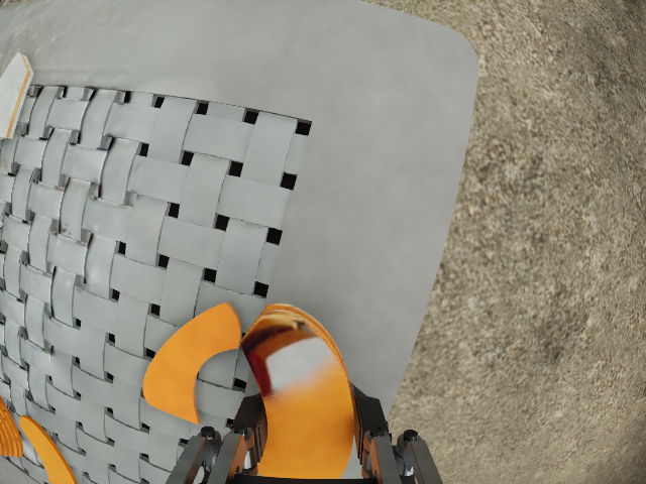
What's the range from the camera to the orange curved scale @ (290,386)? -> The orange curved scale @ (290,386) sits about 136mm away.
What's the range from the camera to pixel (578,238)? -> Pixel (578,238) sits about 573mm away.
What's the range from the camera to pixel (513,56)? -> Pixel (513,56) sits about 548mm away.
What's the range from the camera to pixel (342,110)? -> Pixel (342,110) sits about 189mm away.
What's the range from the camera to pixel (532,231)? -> Pixel (532,231) sits about 571mm away.
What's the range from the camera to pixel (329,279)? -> Pixel (329,279) sits about 195mm away.
